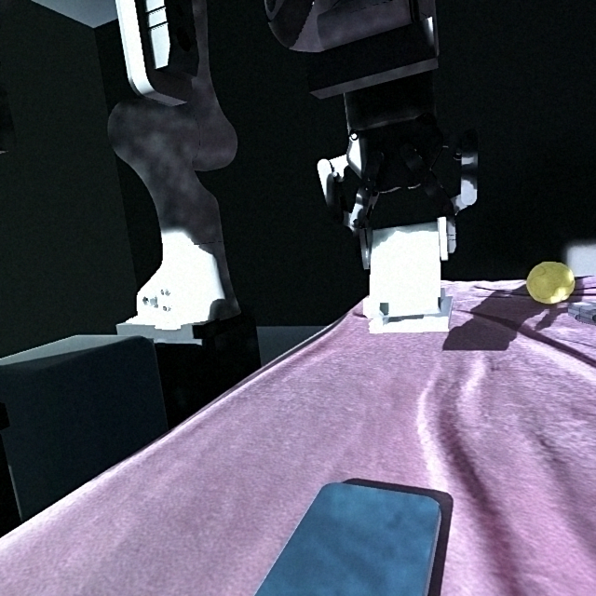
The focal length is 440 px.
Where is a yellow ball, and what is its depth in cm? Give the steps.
Pixel: (552, 274)
Edge pixels: (550, 261), (550, 303)
Apparent size = 303 - 261 = 42 px
Real size ≈ 6.6 cm
Depth = focal length × real size / apparent size = 440 × 6.6 / 42 = 69.1 cm
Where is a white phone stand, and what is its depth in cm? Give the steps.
Pixel: (414, 254)
Edge pixels: (406, 225), (408, 331)
Apparent size = √((408 - 406)² + (331 - 225)²) = 106 px
Real size ≈ 9.7 cm
Depth = focal length × real size / apparent size = 440 × 9.7 / 106 = 40.3 cm
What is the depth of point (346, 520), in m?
0.238
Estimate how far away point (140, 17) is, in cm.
12.5
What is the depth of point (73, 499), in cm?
30.2
